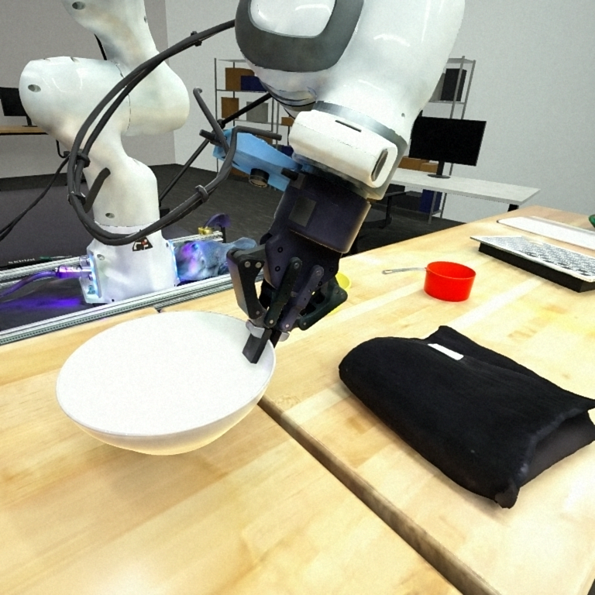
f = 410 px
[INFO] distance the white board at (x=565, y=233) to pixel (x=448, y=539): 114.7 centimetres
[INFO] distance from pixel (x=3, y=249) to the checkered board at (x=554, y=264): 126.2 centimetres
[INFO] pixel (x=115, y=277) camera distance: 73.1 centimetres
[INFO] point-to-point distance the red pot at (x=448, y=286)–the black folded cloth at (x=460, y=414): 36.9 centimetres
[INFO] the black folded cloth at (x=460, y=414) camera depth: 40.8 centimetres
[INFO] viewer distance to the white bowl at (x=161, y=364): 41.3 centimetres
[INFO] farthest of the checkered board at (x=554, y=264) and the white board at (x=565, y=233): the white board
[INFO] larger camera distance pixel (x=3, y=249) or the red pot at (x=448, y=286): pixel (x=3, y=249)
